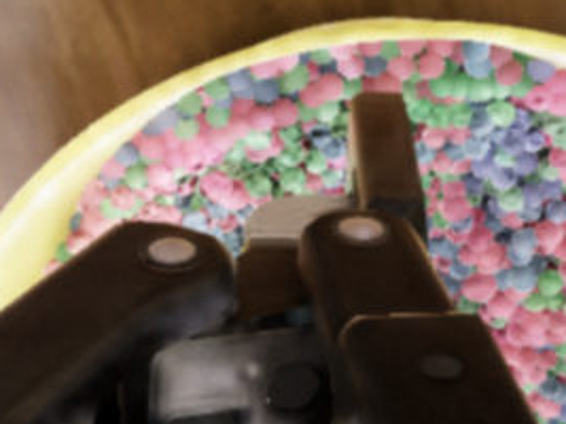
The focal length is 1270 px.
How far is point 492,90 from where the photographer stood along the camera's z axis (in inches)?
9.49

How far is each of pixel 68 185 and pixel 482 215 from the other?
85 millimetres

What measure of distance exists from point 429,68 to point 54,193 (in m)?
0.073

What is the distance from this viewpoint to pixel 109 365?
0.344 ft

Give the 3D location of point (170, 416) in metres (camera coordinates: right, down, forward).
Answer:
(-0.010, 0.019, 0.118)

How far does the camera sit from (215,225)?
259 mm

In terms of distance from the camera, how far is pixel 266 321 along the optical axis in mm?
121

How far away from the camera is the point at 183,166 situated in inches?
9.73

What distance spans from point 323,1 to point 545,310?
8.1cm

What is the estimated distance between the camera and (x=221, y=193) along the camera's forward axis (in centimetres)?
25.0

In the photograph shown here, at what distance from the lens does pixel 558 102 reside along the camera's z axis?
24.1cm

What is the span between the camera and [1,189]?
0.293 meters

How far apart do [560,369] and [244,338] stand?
17.7cm

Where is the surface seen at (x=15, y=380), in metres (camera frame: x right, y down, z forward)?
(-0.021, 0.013, 0.099)
